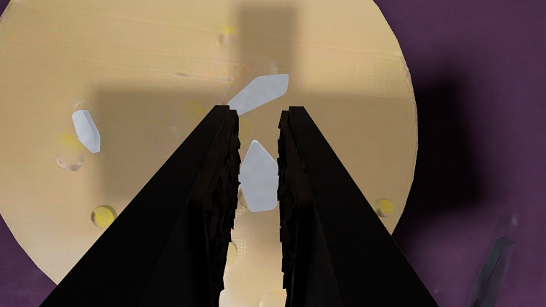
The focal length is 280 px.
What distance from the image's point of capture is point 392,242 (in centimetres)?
2.9

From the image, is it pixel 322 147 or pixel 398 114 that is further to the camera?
pixel 398 114

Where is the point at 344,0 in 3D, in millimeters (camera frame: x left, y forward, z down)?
(-31, 121, -66)

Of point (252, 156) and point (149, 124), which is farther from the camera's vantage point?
point (149, 124)

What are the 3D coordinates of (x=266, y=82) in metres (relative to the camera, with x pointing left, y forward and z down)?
(0.003, 0.123, -0.031)

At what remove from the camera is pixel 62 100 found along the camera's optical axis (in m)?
0.129

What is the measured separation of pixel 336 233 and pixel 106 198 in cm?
14.0

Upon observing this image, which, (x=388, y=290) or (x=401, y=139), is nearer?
(x=388, y=290)

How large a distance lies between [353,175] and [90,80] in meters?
0.131

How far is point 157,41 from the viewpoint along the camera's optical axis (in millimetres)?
125

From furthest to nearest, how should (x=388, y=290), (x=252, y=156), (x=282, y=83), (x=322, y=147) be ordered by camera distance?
(x=282, y=83), (x=252, y=156), (x=322, y=147), (x=388, y=290)

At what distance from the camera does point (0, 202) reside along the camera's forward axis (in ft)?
0.453

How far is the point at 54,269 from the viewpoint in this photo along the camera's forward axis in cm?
14.4

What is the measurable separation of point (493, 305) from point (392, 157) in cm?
9.8

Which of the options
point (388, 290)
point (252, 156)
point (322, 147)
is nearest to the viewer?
point (388, 290)

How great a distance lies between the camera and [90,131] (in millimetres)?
128

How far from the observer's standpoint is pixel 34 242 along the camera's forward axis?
5.57 inches

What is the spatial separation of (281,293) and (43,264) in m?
0.125

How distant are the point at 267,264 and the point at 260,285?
0.040 ft

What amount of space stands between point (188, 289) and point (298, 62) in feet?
0.355

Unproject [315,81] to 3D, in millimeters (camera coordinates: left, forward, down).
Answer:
(-19, 127, -32)

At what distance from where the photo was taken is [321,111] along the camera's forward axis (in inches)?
5.08

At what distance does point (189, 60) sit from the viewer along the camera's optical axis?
12.6cm
